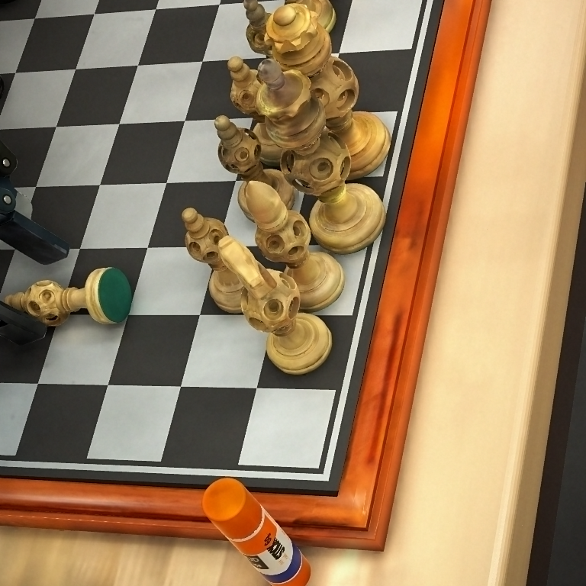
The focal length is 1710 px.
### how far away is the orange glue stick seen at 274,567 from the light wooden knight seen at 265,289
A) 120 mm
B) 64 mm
A

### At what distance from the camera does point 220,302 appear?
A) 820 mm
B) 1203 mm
A

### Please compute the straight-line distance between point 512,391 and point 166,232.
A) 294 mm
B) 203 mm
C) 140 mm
B

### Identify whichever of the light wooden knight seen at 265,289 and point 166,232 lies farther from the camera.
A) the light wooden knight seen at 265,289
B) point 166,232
B

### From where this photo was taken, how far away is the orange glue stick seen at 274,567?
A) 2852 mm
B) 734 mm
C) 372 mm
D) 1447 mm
B

